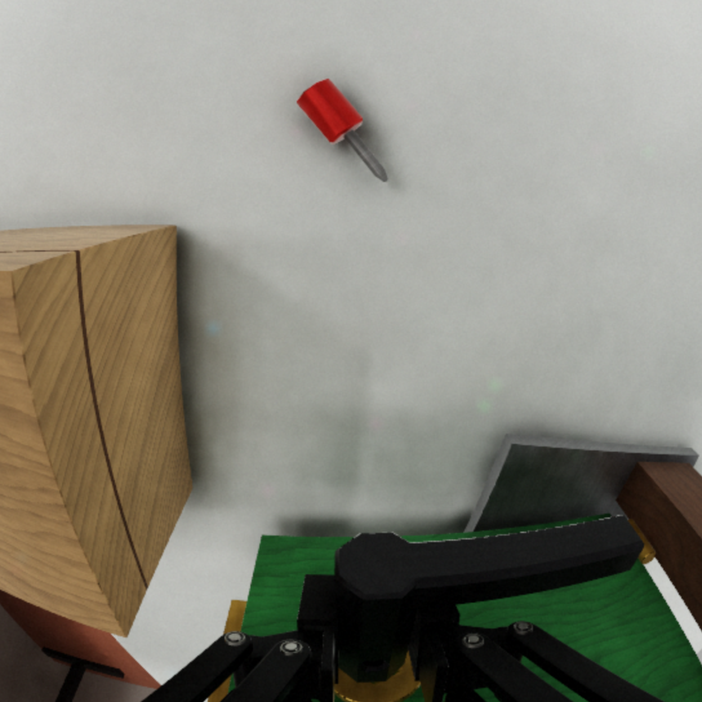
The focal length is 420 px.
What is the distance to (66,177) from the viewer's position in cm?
10.8

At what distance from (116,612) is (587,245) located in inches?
6.95

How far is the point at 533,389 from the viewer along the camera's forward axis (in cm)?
13.7

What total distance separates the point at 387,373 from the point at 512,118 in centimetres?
9.0

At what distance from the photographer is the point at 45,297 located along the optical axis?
58 millimetres

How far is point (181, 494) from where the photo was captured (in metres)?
0.137

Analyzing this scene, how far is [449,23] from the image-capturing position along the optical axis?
0.308 feet

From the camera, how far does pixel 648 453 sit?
13.9 cm

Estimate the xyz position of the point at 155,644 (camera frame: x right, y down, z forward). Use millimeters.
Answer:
(-130, 197, 208)

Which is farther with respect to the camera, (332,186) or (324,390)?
(324,390)

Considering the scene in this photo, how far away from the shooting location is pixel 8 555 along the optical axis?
74 mm

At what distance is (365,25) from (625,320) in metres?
0.130

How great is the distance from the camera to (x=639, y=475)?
0.136 metres

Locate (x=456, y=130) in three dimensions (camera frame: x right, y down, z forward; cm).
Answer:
(3.1, -6.4, 10.7)

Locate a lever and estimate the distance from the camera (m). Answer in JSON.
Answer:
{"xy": [364, 571], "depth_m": 0.070}

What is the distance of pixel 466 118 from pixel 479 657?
5.13 inches

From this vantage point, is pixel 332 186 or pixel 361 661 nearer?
pixel 361 661

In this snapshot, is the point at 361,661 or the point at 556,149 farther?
the point at 556,149
